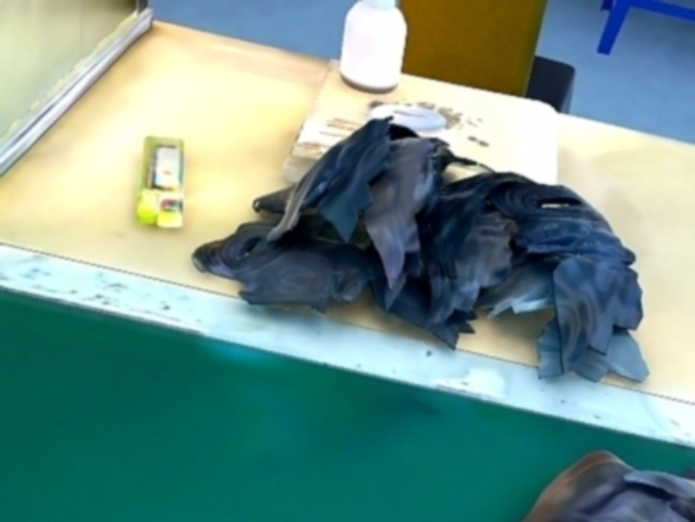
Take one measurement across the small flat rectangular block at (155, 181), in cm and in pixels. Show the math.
Actual span ≈ 2.6 cm
Edges: (139, 180), (183, 183)
Apparent span = sqrt((183 - 139)^2 + (183 - 180)^2) = 44 px
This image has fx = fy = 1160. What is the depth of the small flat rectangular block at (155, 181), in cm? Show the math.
Depth = focal length * actual span / apparent span = 1160 * 2.6 / 44 = 68.5 cm
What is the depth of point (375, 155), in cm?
65.1
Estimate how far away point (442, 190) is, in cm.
67.3
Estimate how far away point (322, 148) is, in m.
0.75
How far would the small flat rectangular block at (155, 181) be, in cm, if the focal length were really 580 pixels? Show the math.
Depth = focal length * actual span / apparent span = 580 * 2.6 / 44 = 34.3 cm
